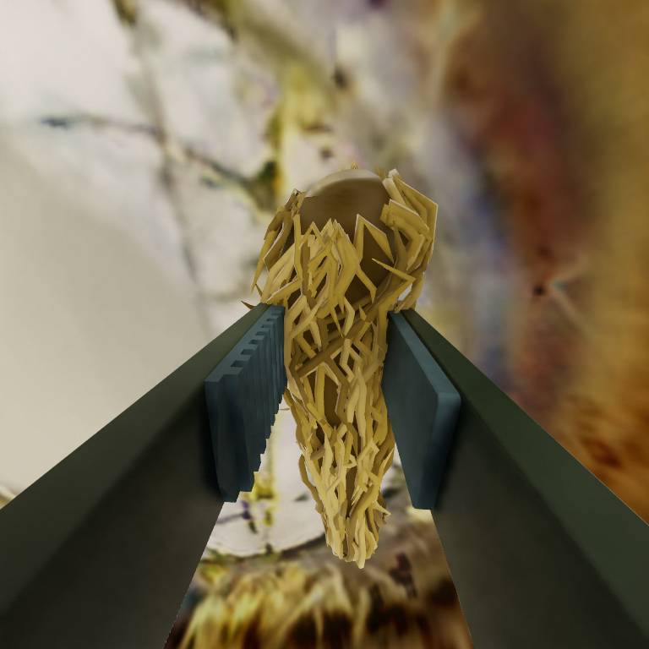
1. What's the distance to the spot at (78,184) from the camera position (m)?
About 0.076 meters.
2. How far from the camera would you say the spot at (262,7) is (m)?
Roughly 0.059 meters from the viewpoint.
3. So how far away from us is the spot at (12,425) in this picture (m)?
Somewhere near 0.113 meters.
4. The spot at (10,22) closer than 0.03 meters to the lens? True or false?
False
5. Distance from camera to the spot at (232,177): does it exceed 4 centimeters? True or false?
True
